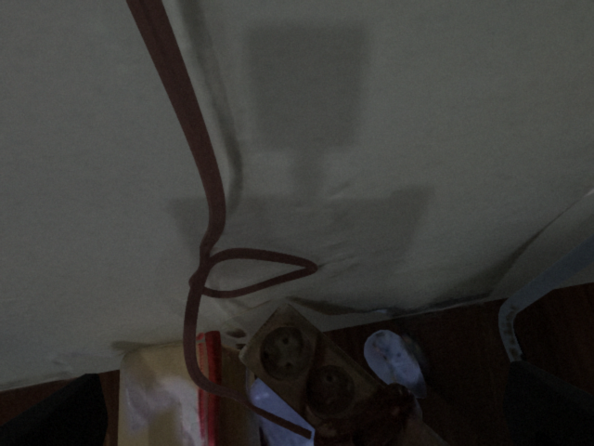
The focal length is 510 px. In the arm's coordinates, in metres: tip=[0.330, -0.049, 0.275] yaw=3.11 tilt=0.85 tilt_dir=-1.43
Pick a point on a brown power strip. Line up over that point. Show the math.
Brown power strip: at (323, 400)
Spot straight below the gripper: (378, 424)
Error right in the image ≈ -0.045 m
Error up in the image ≈ 0.021 m
Image right, in the arm's axes = (cos(yaw), sin(yaw)) = (cos(3.11), sin(3.11)) = (-1.000, 0.032)
Image up, in the arm's axes = (-sin(yaw), cos(yaw)) = (-0.032, -1.000)
Move = error right × image right + error up × image up = -0.045 × (-1.000, 0.032) + 0.021 × (-0.032, -1.000) = (0.044, -0.022) m
New position = tip + move = (0.330, -0.049) + (0.044, -0.022) = (0.374, -0.071) m
Length of the move = √(0.044² + (-0.022)²) = 0.049 m
Lined up to begin with (within 0.02 m)? 0.049 ≥ 0.02, so no
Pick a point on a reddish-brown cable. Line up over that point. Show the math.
Reddish-brown cable: at (160, 24)
Spot straight below the gripper: (378, 424)
Error right in the image ≈ -0.023 m
Error up in the image ≈ 0.076 m
Image right, in the arm's axes = (cos(yaw), sin(yaw)) = (cos(3.11), sin(3.11)) = (-1.000, 0.032)
Image up, in the arm's axes = (-sin(yaw), cos(yaw)) = (-0.032, -1.000)
Move = error right × image right + error up × image up = -0.023 × (-1.000, 0.032) + 0.076 × (-0.032, -1.000) = (0.021, -0.077) m
New position = tip + move = (0.330, -0.049) + (0.021, -0.077) = (0.351, -0.126) m
Length of the move = √(0.021² + (-0.077)²) = 0.080 m
Lined up to begin with (within 0.02 m)? 0.080 ≥ 0.02, so no
